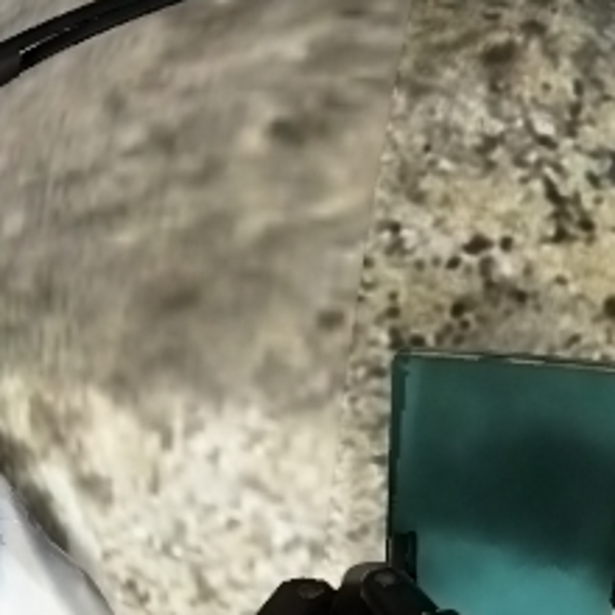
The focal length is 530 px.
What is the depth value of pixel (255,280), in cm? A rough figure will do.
22 centimetres.
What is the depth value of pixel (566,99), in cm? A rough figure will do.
18 centimetres.
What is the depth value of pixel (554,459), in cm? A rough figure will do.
13 centimetres.
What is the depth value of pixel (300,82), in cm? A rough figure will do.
21 centimetres.
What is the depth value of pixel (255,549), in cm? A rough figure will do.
22 centimetres.
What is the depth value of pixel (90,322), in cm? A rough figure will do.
24 centimetres.
